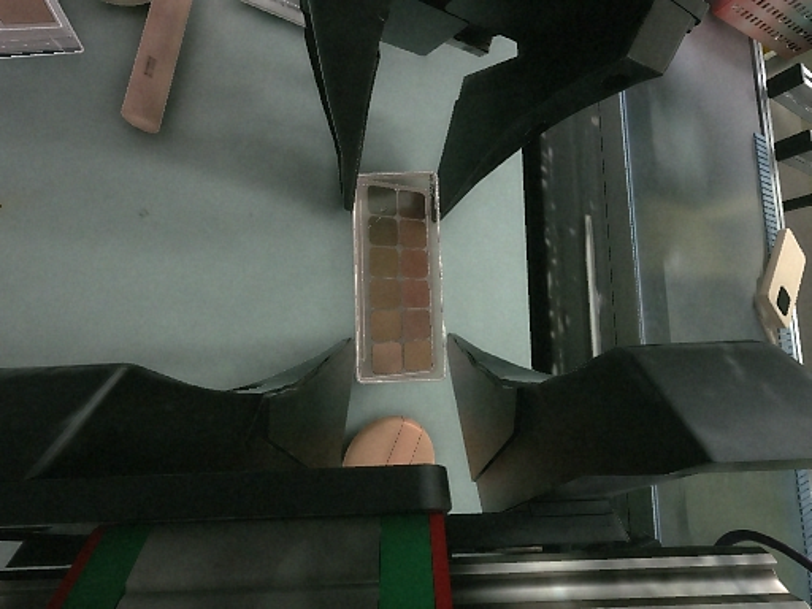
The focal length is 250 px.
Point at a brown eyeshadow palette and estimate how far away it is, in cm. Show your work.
Pixel: (406, 221)
Edges: (394, 171), (401, 381)
Size in the image = √((401 − 394)² + (381 − 171)²) = 210 px
True size ≈ 12.5 cm
Distance = focal length × true size / size in the image = 250 × 12.5 / 210 = 14.9 cm
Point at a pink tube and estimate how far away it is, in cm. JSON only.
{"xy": [151, 86], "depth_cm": 12.3}
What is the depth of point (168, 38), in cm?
12.7
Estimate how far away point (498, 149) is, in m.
0.121
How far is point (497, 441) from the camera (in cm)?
7.1
